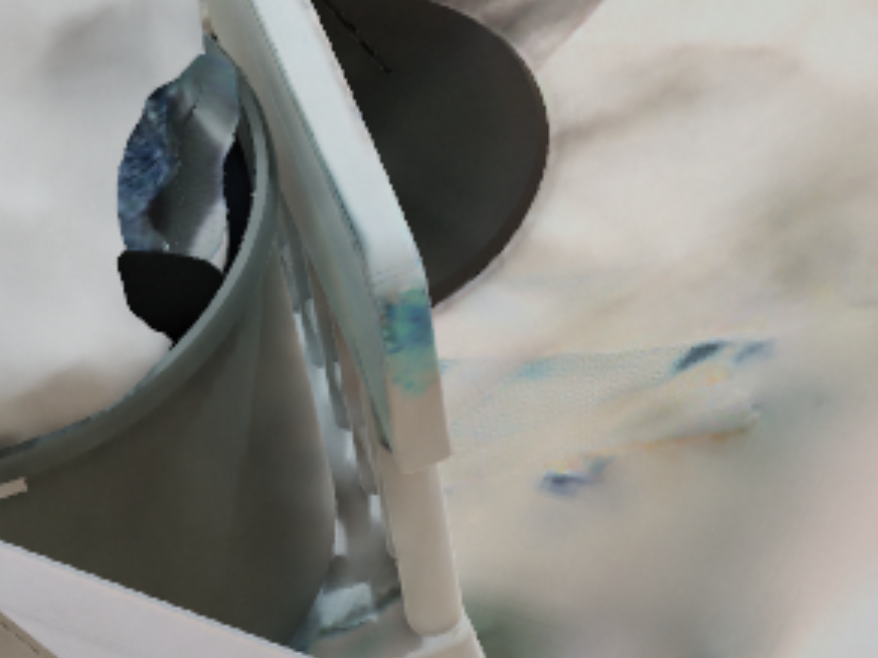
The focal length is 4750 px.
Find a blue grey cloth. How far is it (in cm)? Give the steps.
Position in the image: (176, 155)
Edges: (127, 146), (226, 159)
Size in the image = √((226 − 127)² + (159 − 146)²) = 100 px
Physical size ≈ 5.2 cm
Distance = focal length × physical size ÷ size in the image = 4750 × 5.2 ÷ 100 = 247.0 cm
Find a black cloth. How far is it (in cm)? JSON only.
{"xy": [164, 309], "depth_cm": 242.2}
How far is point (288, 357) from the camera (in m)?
2.56
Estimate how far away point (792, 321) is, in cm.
311.7
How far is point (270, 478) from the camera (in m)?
2.56
